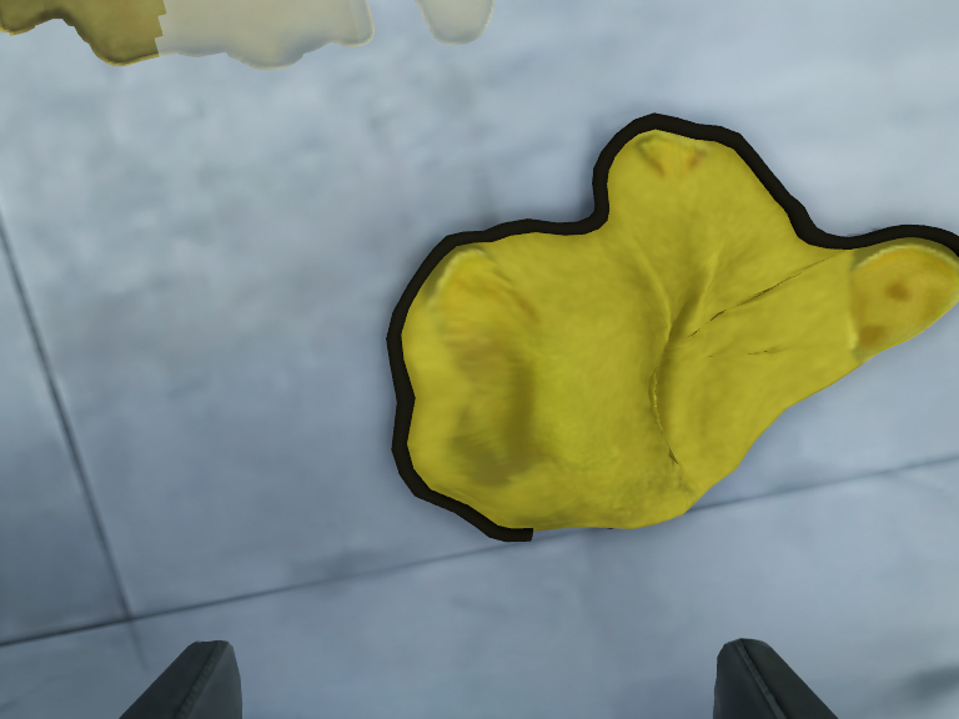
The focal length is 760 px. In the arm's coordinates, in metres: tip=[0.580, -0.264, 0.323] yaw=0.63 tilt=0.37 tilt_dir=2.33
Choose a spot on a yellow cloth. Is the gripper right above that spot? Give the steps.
Yellow cloth: at (582, 341)
Spot straight below the gripper: (494, 351)
Error right in the picture ≈ 0.036 m
Error up in the picture ≈ 0.007 m
Picture right, in the arm's axes = (cos(yaw), sin(yaw)) = (cos(0.63), sin(0.63)) = (0.808, 0.589)
Picture up, in the arm's axes = (-sin(yaw), cos(yaw)) = (-0.589, 0.808)
Move = error right × picture right + error up × picture up = 0.036 × (0.808, 0.589) + 0.007 × (-0.589, 0.808) = (0.025, 0.027) m
New position = tip + move = (0.580, -0.264) + (0.025, 0.027) = (0.605, -0.237) m
Distance to move = √(0.025² + 0.027²) = 0.037 m
Lined up (within 0.02 m)? 0.037 ≥ 0.02, so no
